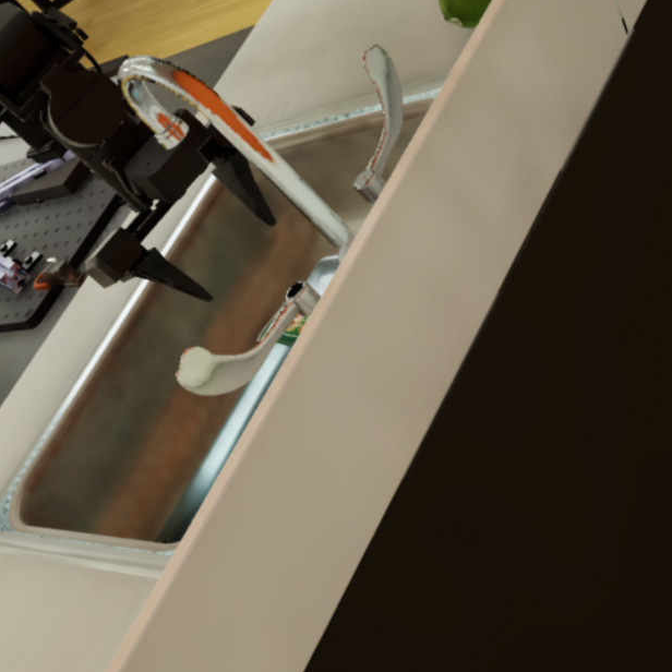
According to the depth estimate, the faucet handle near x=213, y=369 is 0.914 meters from the camera.
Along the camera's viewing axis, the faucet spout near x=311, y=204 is 0.943 meters out.
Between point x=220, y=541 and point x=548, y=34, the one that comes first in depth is point x=220, y=541.
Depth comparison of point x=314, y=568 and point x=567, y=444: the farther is point x=567, y=444.
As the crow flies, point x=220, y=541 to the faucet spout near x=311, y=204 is 0.268 meters.
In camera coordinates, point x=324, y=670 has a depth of 0.811 meters.
